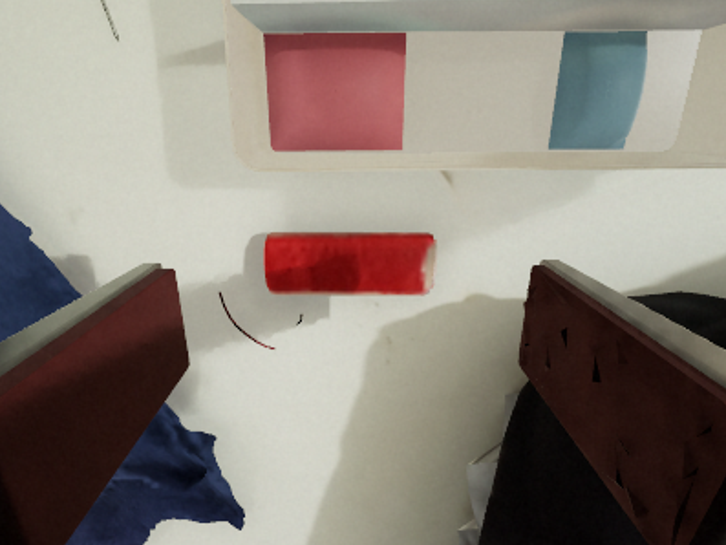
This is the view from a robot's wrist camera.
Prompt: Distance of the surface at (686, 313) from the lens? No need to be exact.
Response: 11 cm

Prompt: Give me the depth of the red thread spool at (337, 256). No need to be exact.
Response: 12 cm

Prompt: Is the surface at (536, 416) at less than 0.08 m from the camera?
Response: no

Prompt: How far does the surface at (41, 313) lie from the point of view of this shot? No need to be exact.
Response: 12 cm

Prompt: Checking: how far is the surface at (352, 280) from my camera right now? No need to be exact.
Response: 12 cm

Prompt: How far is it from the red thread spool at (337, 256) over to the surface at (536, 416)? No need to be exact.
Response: 7 cm

